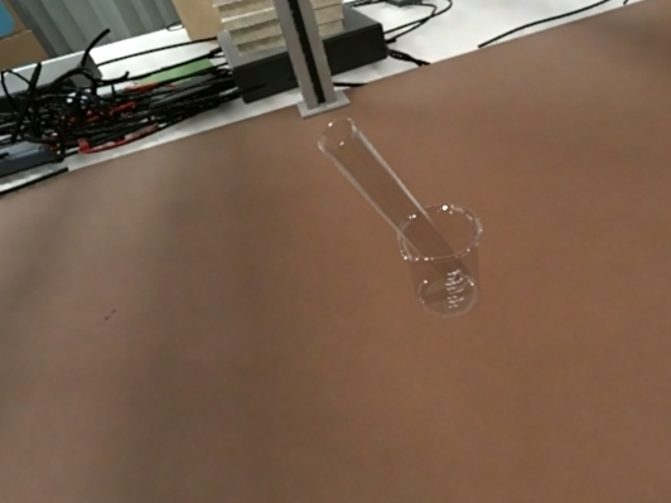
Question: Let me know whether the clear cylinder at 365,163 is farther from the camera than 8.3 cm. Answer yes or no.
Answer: Yes.

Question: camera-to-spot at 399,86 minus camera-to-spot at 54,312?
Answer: by 17.7 cm

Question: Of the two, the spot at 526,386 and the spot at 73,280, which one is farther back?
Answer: The spot at 73,280 is more distant.

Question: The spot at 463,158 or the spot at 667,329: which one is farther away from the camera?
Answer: The spot at 463,158 is further.

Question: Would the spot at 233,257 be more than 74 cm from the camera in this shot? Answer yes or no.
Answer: No.

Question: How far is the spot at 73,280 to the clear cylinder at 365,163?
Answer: Best guess: 32.9 cm.

